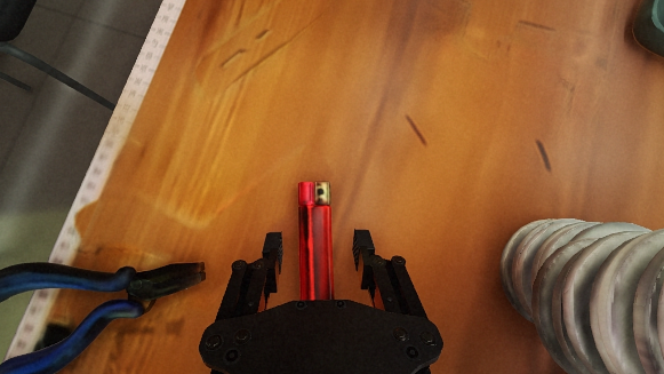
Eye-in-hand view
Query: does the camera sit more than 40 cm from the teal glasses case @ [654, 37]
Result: No.
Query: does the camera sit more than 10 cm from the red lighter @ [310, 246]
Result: Yes.
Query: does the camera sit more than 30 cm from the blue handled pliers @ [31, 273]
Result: No.
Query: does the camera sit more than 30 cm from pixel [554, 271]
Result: No.
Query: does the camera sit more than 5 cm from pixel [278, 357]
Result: Yes.
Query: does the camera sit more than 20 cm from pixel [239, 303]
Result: No.
